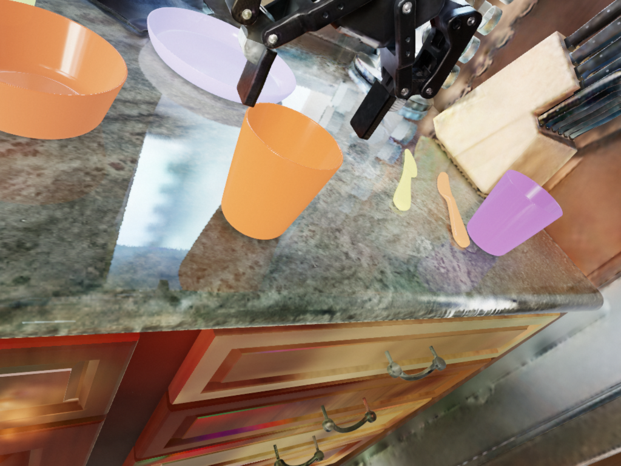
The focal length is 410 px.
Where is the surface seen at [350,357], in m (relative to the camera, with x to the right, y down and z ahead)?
(0.046, 0.143, 0.477)

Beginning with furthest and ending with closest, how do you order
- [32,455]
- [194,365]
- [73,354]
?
[32,455]
[194,365]
[73,354]

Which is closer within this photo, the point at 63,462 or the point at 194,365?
the point at 194,365

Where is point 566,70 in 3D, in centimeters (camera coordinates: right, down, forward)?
(33.6, -21.4, 54.4)

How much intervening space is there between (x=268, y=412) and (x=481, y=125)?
52.4cm

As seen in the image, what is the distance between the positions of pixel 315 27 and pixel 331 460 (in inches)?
40.66

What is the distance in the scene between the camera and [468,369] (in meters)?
0.71

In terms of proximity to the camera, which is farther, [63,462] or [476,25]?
[63,462]

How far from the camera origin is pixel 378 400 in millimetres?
684

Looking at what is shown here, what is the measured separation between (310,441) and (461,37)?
0.74 metres

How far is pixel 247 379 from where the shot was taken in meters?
0.43

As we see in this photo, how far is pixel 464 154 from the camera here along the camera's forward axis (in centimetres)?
67.0

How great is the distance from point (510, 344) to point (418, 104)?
44.9cm

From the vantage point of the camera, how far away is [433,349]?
1.772 ft

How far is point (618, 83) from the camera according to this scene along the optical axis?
50.0cm

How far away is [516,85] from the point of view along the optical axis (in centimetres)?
60.1

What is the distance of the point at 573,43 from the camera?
55.4 centimetres
